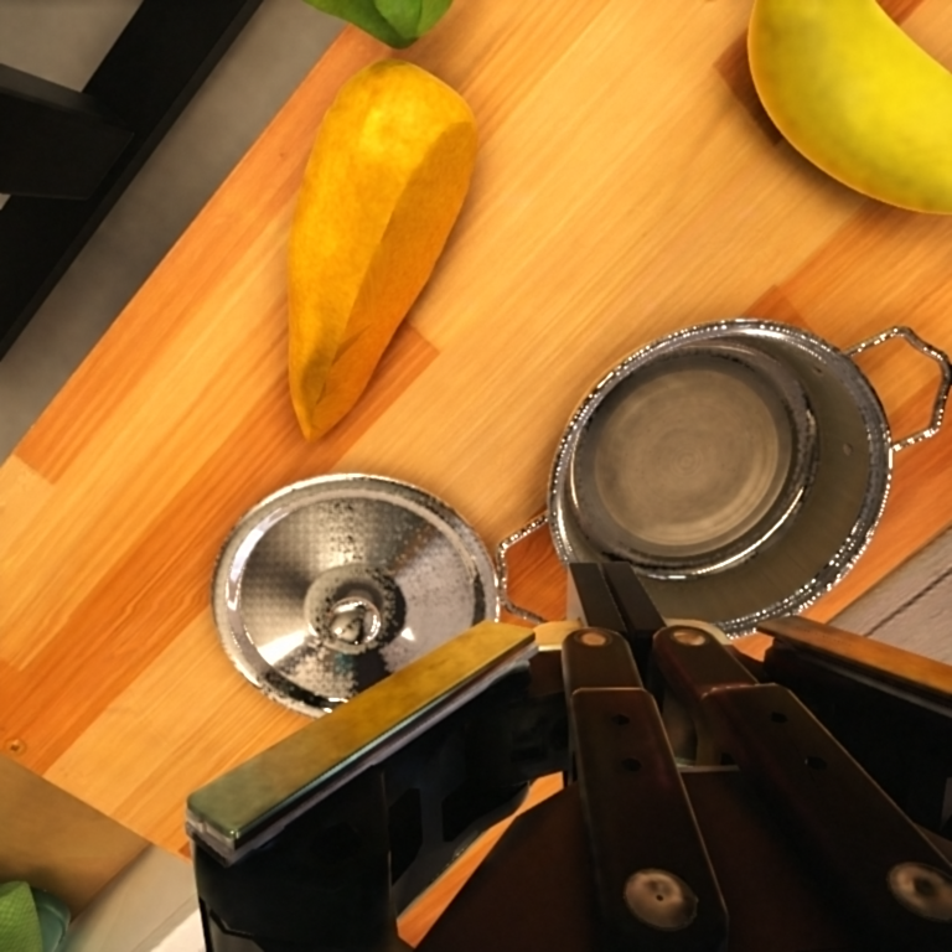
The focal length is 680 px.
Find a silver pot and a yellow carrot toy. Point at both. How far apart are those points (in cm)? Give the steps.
Silver pot: at (744, 522), depth ≈ 23.2 cm
Yellow carrot toy: at (388, 155), depth ≈ 15.4 cm
Difference in the image plane ≈ 14.2 cm
Depth difference = 23.2 - 15.4 = 7.8 cm
Total distance = √(difference in the image plane² + depth difference²) = √(14.2² + 7.8²) = 16.2 cm
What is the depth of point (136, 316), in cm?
20.3
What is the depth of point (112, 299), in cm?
74.5
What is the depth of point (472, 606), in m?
0.239
